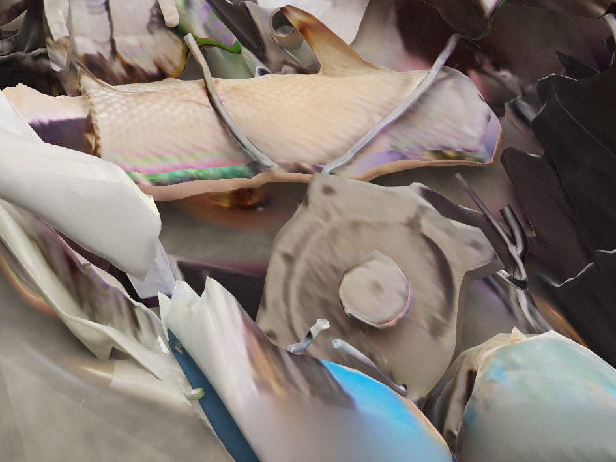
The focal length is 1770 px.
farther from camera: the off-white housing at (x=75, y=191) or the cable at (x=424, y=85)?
the cable

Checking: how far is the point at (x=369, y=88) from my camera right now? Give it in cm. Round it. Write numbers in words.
one hundred forty centimetres

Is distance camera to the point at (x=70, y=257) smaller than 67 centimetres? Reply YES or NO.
NO

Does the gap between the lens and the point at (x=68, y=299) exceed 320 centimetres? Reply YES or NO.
NO

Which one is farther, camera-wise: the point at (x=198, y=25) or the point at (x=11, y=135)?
the point at (x=198, y=25)

